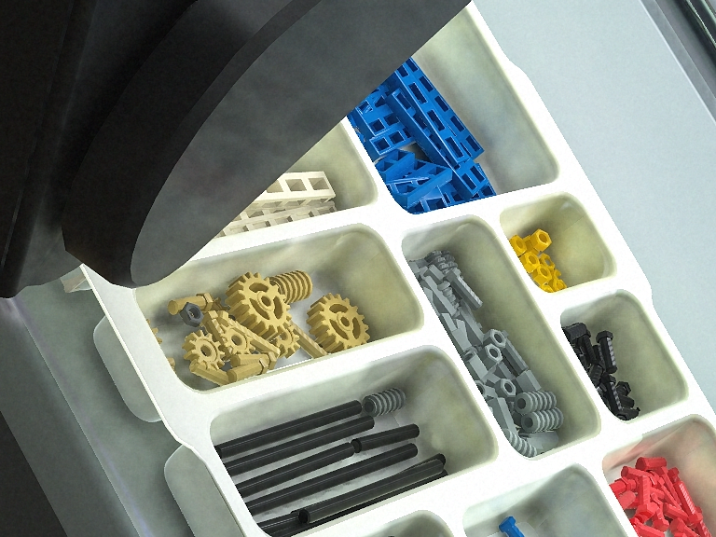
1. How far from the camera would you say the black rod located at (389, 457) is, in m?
0.768
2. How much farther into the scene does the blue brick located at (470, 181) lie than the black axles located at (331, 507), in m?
0.151
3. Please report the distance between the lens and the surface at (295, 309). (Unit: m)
0.782
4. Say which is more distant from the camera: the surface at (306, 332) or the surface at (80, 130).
surface at (306, 332)
